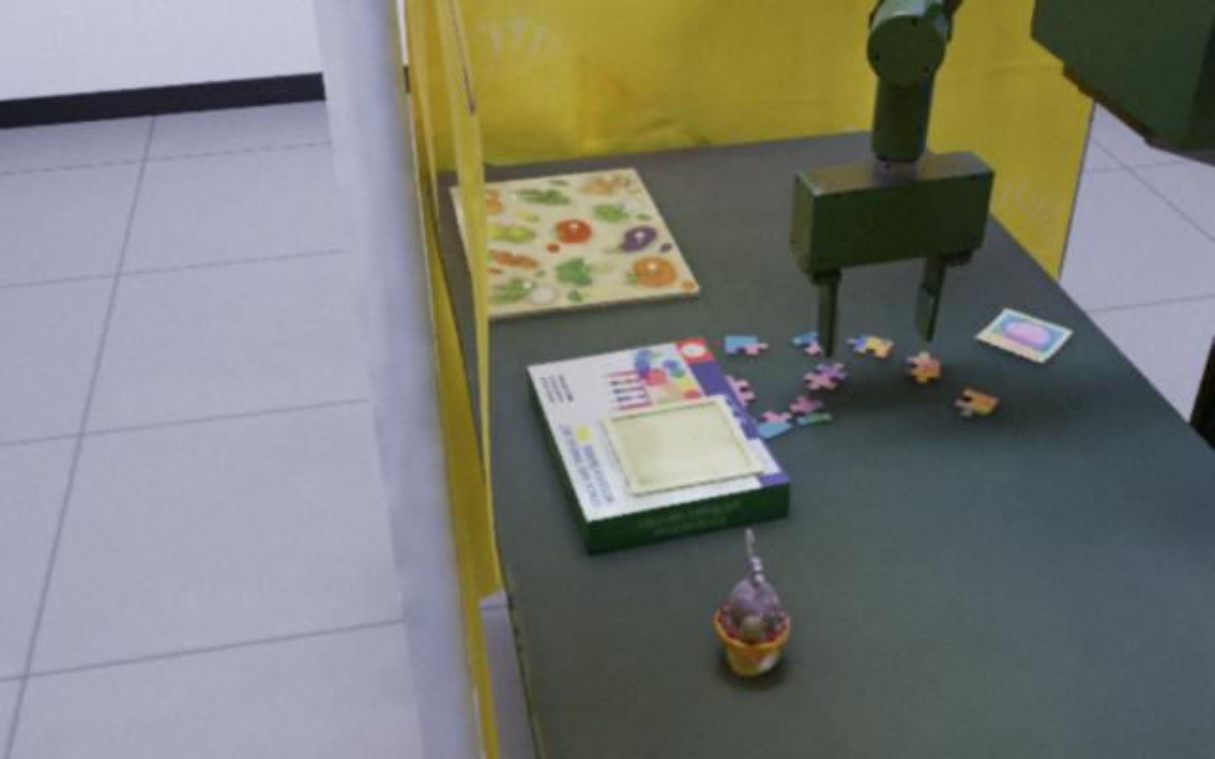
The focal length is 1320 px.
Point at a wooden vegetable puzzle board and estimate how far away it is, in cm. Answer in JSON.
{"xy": [528, 213], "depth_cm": 148.1}
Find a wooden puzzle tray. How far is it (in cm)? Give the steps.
Position in the image: (655, 443)
Endpoints: (615, 456), (744, 433)
Span in the image = sqrt((744 - 615)^2 + (456 - 433)^2) = 131 px
Physical span: about 10.9 cm
Distance = focal length * physical span / span in the image = 1320 * 10.9 / 131 = 109.8 cm
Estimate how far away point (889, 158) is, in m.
1.058
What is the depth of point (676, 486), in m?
1.025
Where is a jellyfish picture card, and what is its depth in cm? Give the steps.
Position in the image: (1045, 342)
Endpoints: (991, 323), (1058, 347)
Span in the image = sqrt((1058 - 991)^2 + (347 - 323)^2) = 71 px
Physical span: about 6.7 cm
Distance = focal length * physical span / span in the image = 1320 * 6.7 / 71 = 124.6 cm
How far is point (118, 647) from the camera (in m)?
1.965
